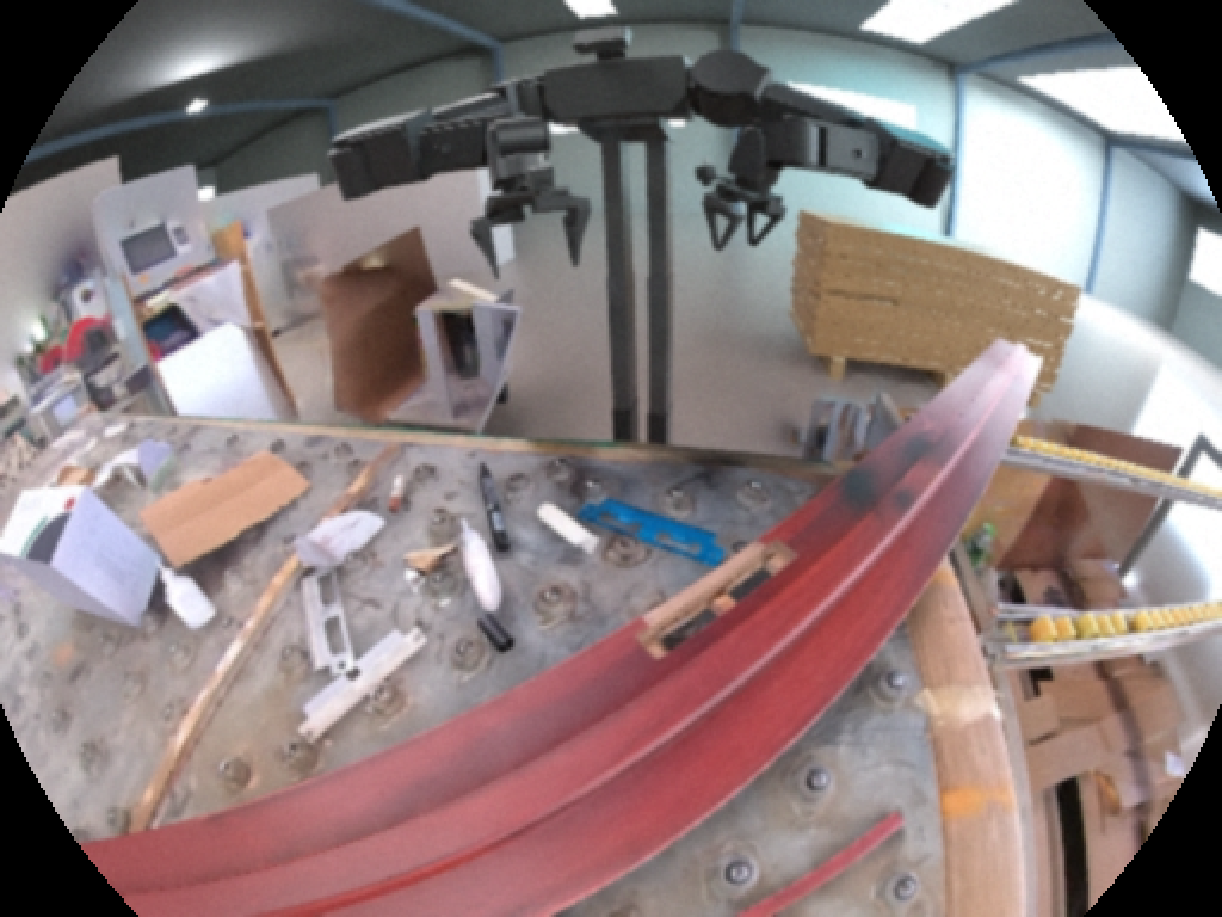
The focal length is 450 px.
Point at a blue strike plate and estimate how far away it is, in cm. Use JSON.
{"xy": [628, 517], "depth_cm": 42.6}
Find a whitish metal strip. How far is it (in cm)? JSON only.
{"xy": [397, 650], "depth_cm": 29.8}
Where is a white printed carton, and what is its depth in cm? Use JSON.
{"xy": [130, 567], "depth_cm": 28.6}
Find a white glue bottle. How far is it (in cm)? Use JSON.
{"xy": [488, 576], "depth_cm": 32.6}
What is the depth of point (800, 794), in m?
0.204
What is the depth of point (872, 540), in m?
0.317
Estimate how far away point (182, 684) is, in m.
0.250
